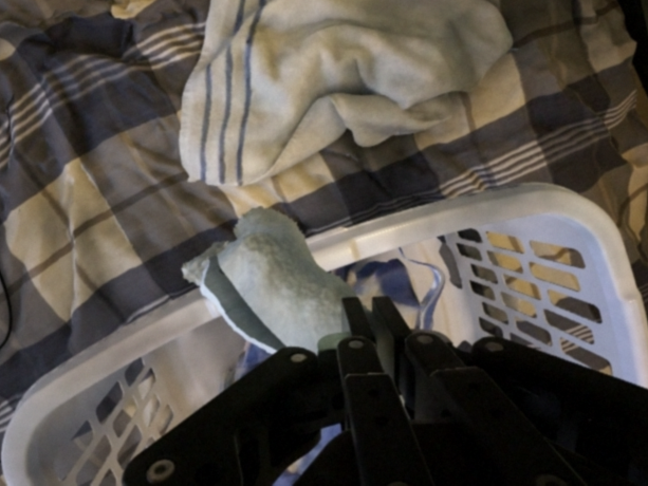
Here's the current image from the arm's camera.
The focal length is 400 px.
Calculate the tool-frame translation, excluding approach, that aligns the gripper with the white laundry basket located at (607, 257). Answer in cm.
24.9 centimetres to the right, 2.9 centimetres down

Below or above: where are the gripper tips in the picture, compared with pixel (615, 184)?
below

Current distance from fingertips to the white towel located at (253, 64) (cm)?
38.7 centimetres

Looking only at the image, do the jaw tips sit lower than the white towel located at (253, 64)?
yes

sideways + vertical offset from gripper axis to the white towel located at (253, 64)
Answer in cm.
7.4 centimetres to the left, 15.7 centimetres up

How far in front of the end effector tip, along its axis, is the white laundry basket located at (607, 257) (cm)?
18.6 centimetres

